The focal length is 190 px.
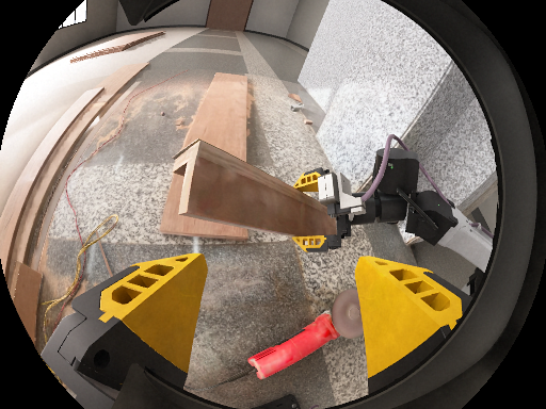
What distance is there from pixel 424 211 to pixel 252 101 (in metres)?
1.157

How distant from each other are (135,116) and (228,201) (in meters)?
0.963

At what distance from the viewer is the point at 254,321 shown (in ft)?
1.359

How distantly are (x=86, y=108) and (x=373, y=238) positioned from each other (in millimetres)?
1708

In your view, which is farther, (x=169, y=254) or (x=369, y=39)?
(x=369, y=39)

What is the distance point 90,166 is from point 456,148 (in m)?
1.429

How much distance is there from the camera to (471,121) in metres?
0.376

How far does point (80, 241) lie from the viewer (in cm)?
36.2

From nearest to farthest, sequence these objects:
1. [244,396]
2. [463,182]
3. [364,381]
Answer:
[244,396] → [364,381] → [463,182]

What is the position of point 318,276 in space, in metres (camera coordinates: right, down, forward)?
(0.135, 0.215, 0.534)

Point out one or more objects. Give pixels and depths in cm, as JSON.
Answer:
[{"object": "long thin strip", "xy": [60, 189], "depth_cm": 40.5}, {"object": "red angle grinder", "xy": [346, 307], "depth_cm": 39.0}, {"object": "long wooden plank", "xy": [84, 99], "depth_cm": 68.0}]

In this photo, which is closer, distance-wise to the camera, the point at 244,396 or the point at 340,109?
the point at 244,396

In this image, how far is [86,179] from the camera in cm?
47.6

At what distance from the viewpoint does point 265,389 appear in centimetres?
30.7

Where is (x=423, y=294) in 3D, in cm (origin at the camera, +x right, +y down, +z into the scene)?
(5.3, 3.1, 4.7)

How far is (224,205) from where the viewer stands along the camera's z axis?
210mm

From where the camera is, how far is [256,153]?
2.578 feet

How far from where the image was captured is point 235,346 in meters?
0.362
